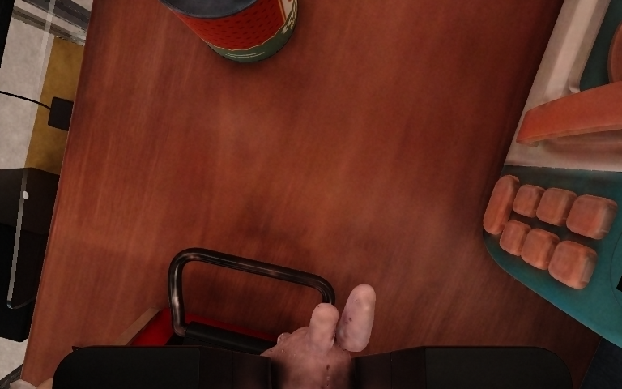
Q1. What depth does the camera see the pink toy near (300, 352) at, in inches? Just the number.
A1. 4.6

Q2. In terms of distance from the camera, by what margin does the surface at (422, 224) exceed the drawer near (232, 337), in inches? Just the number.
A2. 1.4

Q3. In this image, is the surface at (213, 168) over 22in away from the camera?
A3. no

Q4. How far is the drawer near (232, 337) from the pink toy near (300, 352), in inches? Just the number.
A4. 4.3

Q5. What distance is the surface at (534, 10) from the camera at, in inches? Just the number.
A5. 8.9

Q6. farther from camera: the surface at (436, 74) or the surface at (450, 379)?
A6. surface at (436, 74)

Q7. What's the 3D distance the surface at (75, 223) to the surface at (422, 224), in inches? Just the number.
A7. 9.6

